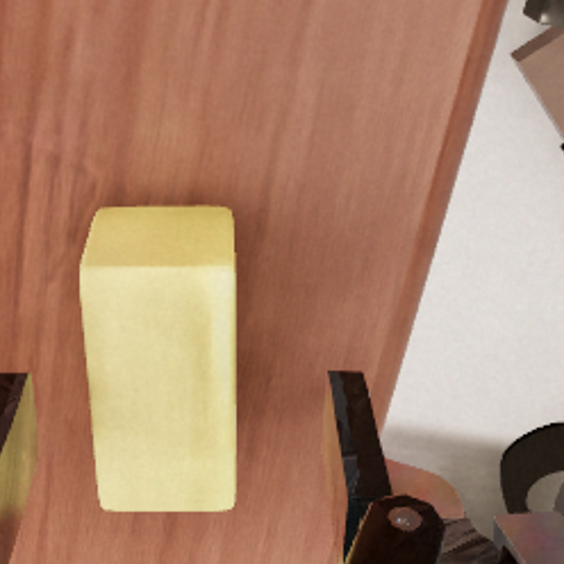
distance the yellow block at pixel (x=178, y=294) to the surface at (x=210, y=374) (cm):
1.9
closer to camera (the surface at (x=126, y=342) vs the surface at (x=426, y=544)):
surface at (x=426, y=544)
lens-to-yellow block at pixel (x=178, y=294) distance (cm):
16.7
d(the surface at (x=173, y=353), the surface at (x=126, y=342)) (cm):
1.0
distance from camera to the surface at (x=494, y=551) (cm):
13.9
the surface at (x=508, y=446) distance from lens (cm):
120.3
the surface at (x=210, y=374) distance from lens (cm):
17.6
